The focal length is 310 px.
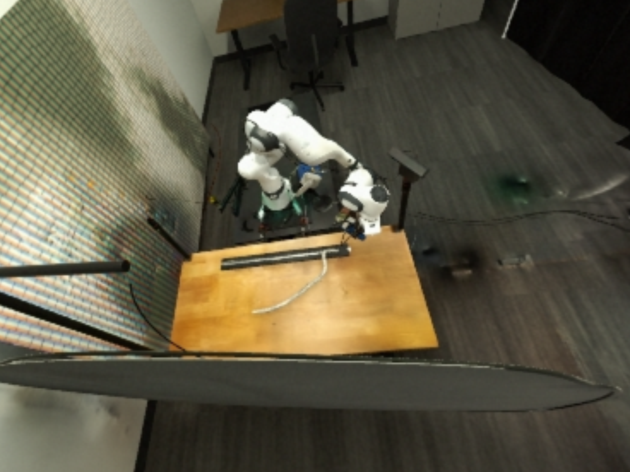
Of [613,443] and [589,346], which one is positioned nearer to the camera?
[613,443]

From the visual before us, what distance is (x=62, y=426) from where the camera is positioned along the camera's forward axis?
4.254 ft

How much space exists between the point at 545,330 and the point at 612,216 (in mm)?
993

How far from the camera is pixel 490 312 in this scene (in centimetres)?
208.2

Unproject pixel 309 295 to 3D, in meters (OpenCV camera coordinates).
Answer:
(-0.041, 0.281, 1.487)

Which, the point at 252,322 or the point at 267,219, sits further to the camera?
the point at 267,219

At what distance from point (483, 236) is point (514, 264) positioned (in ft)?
0.835

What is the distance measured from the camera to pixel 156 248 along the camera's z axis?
6.110 ft

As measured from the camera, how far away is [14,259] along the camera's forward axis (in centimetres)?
101.1

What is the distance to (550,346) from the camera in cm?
195.3

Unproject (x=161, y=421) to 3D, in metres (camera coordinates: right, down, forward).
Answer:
(-1.007, 1.206, 1.924)

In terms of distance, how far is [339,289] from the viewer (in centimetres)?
148.4

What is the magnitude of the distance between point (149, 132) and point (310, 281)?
1555 millimetres

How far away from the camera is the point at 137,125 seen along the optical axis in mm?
1907

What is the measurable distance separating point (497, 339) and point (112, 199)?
7.728 feet

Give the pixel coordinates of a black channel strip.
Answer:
(237,264)

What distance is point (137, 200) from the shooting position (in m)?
1.765

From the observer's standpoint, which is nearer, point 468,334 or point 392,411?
point 392,411
